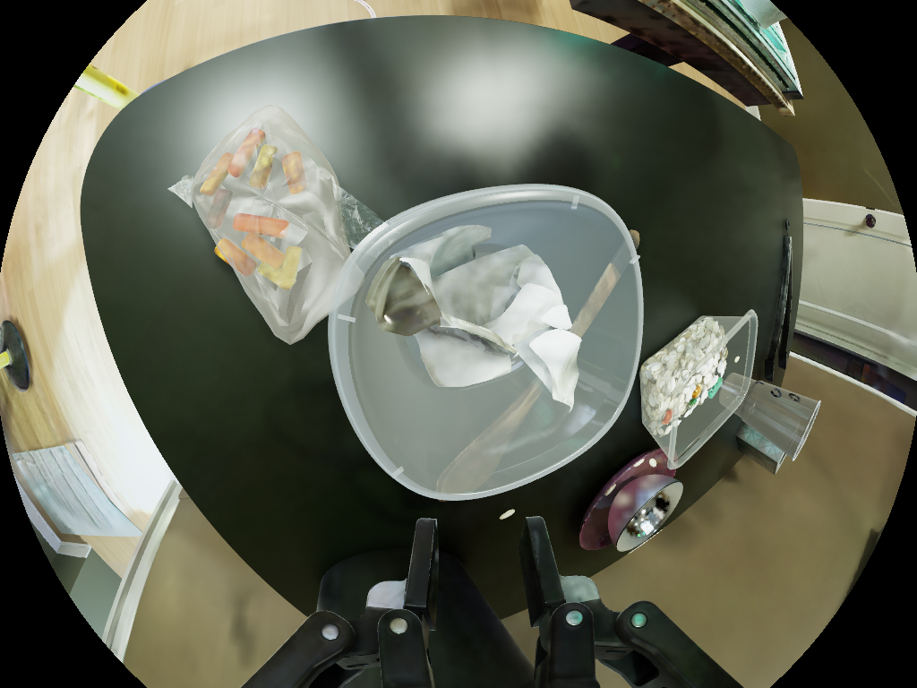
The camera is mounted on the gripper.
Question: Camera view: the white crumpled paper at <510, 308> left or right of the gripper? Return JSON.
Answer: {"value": "right"}

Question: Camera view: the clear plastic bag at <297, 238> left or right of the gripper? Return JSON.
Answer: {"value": "left"}

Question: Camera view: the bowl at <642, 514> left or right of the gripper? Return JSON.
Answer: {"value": "right"}

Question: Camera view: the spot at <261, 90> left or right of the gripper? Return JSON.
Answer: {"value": "left"}

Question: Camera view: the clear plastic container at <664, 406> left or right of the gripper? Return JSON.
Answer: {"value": "right"}

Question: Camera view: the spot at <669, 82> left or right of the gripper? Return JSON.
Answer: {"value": "right"}

